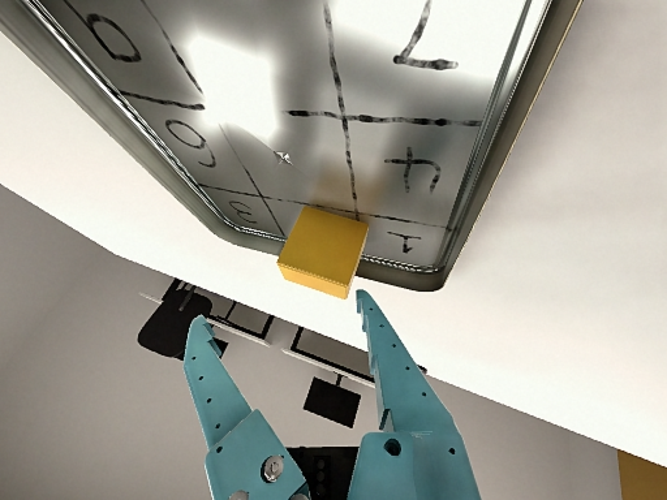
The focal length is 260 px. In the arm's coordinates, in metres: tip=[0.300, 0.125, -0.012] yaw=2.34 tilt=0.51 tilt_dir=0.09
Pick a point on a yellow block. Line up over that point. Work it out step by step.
Yellow block: pixel (318, 261)
Spot straight below the gripper: (327, 285)
Offset right in the image ≈ -0.008 m
Offset up in the image ≈ 0.006 m
Image right, in the arm's axes = (cos(yaw), sin(yaw)) = (cos(2.34), sin(2.34)) = (-0.696, 0.718)
Image up, in the arm's axes = (-sin(yaw), cos(yaw)) = (-0.718, -0.696)
Move = offset right × image right + offset up × image up = -0.008 × (-0.696, 0.718) + 0.006 × (-0.718, -0.696) = (0.001, -0.010) m
Goal = tip + move = (0.300, 0.125) + (0.001, -0.010) = (0.301, 0.115) m
Length of the move = √(0.001² + (-0.010)²) = 0.010 m
Lined up to begin with (within 0.02 m)? 0.010 < 0.02, so yes
